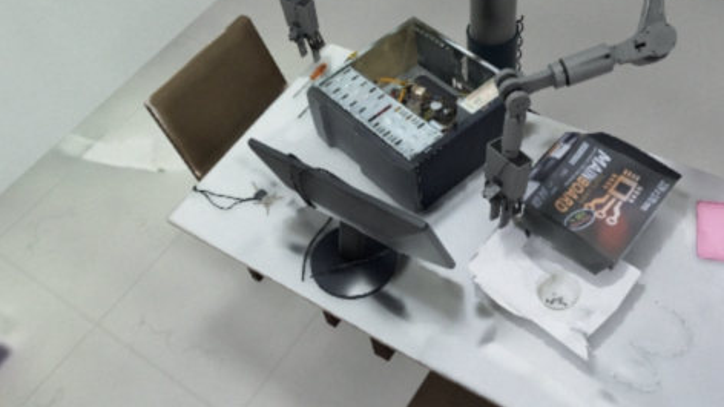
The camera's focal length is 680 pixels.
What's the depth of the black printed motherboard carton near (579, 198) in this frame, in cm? 158 cm.
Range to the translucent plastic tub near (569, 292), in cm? 152 cm.
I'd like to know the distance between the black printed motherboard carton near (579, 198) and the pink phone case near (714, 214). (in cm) 34 cm.
